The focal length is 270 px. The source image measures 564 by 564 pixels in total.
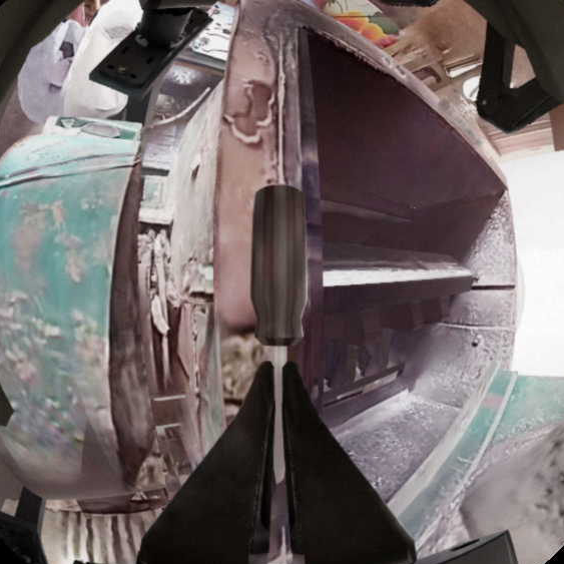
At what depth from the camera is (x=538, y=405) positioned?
24.9 centimetres

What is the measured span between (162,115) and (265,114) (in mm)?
1048

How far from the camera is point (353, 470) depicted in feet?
0.150

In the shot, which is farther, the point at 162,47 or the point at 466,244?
the point at 466,244

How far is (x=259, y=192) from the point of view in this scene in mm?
98

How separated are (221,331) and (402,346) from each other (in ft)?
2.473

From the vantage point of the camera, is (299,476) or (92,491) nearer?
(299,476)

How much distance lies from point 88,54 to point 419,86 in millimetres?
999

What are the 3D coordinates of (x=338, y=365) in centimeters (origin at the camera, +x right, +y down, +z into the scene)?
(13.6, 20.4, 62.7)

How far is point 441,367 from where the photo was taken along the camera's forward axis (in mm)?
621

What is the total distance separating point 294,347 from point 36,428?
200 millimetres

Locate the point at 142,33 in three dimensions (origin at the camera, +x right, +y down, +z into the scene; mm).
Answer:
(-179, -311, 201)

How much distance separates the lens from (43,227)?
0.137 meters

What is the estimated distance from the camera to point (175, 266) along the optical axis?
1.290 ft

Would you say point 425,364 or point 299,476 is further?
point 425,364

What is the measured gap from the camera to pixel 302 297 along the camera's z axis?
3.63 inches

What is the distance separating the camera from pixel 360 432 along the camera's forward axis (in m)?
0.541
